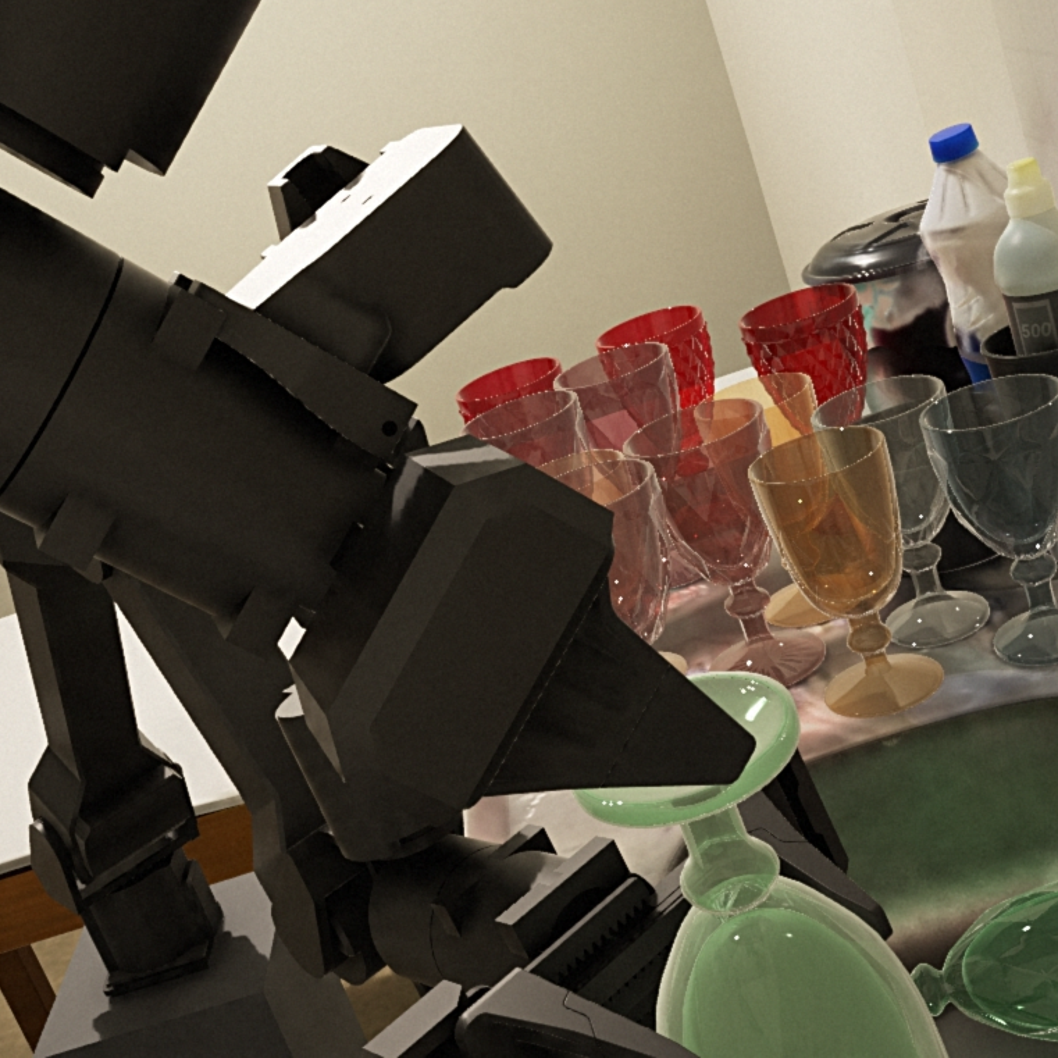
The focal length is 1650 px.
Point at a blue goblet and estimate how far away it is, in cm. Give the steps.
Location: (1016, 470)
Edge pixels: (986, 381), (1057, 663)
Size in pixels = √((1057 - 986)² + (663 - 381)²) = 291 px
Physical size ≈ 16.6 cm
Depth = focal length · physical size / size in pixels = 1650 · 16.6 / 291 = 94.1 cm
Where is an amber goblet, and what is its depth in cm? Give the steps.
Location: (830, 551)
Edge pixels: (810, 433), (881, 715)
Size in pixels = √((881 - 810)² + (715 - 433)²) = 291 px
Physical size ≈ 16.9 cm
Depth = focal length · physical size / size in pixels = 1650 · 16.9 / 291 = 95.8 cm
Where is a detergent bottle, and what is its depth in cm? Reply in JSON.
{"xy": [1030, 264], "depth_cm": 97.1}
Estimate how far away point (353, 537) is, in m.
0.324
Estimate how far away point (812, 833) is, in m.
0.580
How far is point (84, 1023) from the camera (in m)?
0.946
